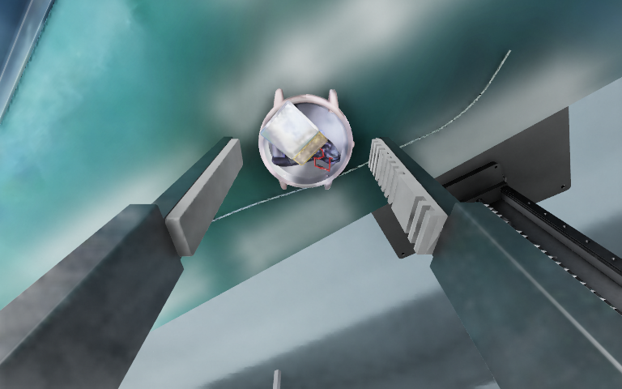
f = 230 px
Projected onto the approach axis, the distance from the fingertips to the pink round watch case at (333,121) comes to 1.2 cm.
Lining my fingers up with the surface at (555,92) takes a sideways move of 11.4 cm to the right.
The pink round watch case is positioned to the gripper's right.
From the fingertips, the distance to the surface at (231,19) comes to 5.7 cm.
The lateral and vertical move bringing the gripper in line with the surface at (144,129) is 7.6 cm to the left and 0.5 cm up.
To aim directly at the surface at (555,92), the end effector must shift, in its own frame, up.
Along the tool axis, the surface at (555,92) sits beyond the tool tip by 1.8 cm.
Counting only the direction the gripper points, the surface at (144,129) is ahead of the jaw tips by 1.7 cm.
